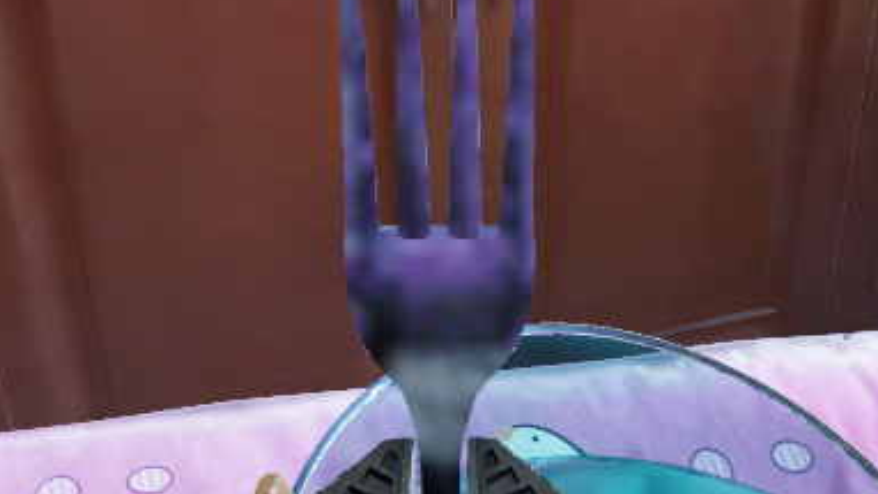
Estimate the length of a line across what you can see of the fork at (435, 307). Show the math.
Actual size ≈ 2.5 cm
Endpoints: (351, 308), (528, 306)
Apparent size = √((528 - 351)² + (308 - 306)²) = 177 px
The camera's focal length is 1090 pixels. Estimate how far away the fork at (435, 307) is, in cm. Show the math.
Distance from the camera = focal length · actual size / apparent size = 1090 · 2.5 / 177 = 15.4 cm
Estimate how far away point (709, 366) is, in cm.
23.0
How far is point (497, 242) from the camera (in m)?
0.148
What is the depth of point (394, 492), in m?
0.147
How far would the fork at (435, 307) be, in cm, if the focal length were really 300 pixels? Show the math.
Distance from the camera = focal length · actual size / apparent size = 300 · 2.5 / 177 = 4.2 cm
